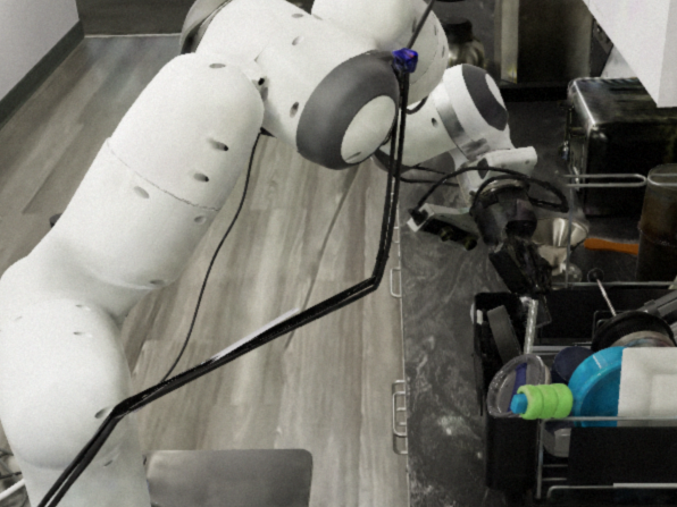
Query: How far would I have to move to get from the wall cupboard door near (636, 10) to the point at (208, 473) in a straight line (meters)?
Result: 0.81
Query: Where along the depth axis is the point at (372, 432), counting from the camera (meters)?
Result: 2.62
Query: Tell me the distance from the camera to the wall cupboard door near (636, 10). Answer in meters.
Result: 1.13
